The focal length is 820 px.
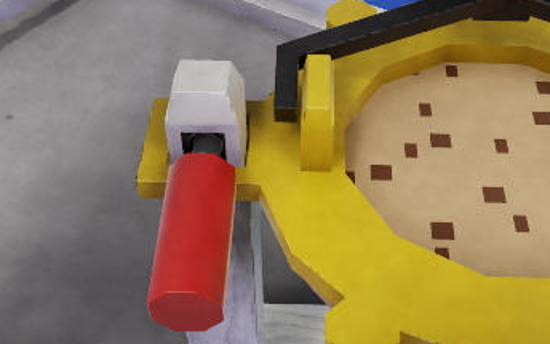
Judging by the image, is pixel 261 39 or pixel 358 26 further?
pixel 261 39

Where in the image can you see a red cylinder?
[178, 268]

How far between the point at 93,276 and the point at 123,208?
0.118 feet

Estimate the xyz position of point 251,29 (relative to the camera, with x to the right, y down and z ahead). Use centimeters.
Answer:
(-1.2, -7.5, 43.6)

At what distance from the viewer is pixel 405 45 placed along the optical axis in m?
0.21

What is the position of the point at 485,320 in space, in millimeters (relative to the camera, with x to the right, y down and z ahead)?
(40, 28, 155)

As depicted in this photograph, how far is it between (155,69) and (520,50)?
23.4cm

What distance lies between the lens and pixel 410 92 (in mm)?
211

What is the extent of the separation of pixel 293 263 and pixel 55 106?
25.4cm

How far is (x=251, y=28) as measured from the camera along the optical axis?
0.44 meters

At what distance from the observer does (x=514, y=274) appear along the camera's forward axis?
0.17 meters

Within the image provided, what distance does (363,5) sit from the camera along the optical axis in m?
0.23

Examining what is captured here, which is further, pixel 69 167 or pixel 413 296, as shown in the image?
pixel 69 167

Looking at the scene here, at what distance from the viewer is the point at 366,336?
0.15 m

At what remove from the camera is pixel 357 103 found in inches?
7.97

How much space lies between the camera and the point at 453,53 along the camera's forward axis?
0.713ft

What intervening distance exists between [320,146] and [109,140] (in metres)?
0.22

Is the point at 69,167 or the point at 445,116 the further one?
the point at 69,167
